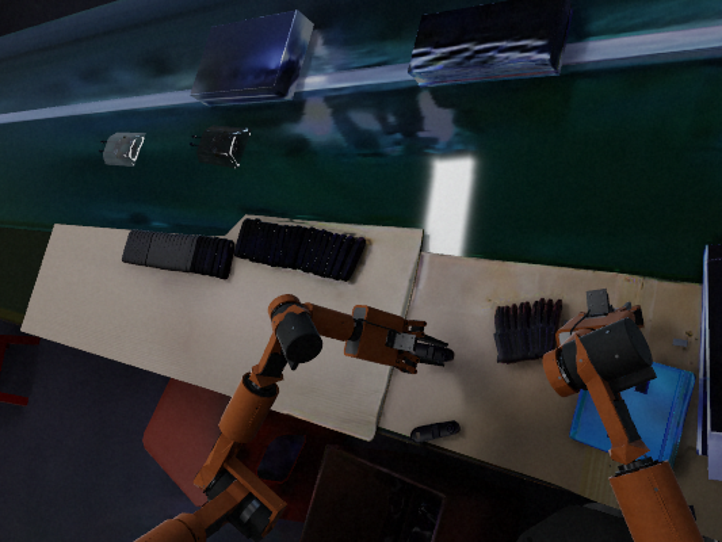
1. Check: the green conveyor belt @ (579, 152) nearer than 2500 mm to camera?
yes
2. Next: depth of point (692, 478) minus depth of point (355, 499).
-852 mm
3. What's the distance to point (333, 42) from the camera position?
1581 mm
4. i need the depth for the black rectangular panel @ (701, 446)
871 mm
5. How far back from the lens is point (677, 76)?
1042 mm
